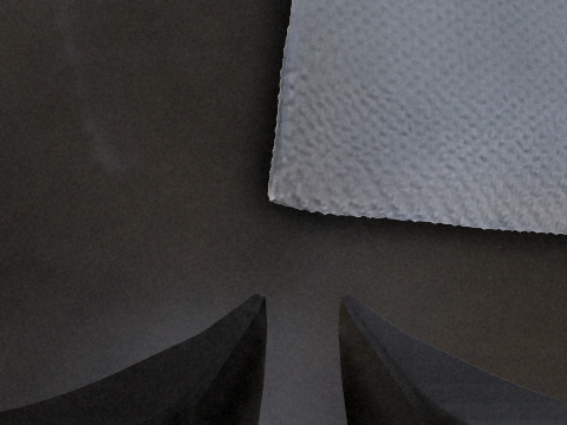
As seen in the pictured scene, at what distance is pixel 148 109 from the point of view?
0.602 feet

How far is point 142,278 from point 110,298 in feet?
0.041

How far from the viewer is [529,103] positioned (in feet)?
0.660

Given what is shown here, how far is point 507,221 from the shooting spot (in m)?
0.196

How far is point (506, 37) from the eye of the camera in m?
0.199

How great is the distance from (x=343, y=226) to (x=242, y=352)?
0.124m

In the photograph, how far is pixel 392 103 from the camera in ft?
0.615

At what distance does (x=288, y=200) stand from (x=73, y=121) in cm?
7.8

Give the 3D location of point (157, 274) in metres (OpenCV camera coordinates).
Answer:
(-0.044, 0.022, 0.183)

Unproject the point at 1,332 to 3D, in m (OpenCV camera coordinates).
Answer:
(-0.092, 0.039, 0.172)

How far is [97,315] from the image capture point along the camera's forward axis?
178 millimetres

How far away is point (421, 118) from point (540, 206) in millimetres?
60

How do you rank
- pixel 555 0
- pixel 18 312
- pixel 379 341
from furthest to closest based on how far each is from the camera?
1. pixel 555 0
2. pixel 18 312
3. pixel 379 341

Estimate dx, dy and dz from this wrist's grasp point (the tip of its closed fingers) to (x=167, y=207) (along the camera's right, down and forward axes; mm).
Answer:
(-46, -24, 66)

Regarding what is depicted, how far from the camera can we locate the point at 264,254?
19.1 centimetres

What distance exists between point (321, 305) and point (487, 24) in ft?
0.414

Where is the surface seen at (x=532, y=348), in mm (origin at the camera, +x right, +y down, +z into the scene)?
(105, 58, 214)

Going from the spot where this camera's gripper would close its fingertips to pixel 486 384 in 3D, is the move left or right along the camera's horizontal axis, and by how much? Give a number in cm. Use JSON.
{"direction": "right", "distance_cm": 1.7}

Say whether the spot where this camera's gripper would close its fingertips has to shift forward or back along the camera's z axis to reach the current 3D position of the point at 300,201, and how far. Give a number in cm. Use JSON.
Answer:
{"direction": "forward", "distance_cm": 6.1}

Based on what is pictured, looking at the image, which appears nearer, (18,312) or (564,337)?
(18,312)

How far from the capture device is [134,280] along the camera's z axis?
0.594ft

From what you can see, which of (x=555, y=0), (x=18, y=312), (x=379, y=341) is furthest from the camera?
(x=555, y=0)

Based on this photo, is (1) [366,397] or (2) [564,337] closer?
(1) [366,397]

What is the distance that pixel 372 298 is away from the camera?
0.200 meters

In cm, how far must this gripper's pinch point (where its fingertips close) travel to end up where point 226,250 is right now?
7.5

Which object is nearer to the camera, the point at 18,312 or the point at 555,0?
the point at 18,312

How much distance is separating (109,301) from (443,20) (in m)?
0.159
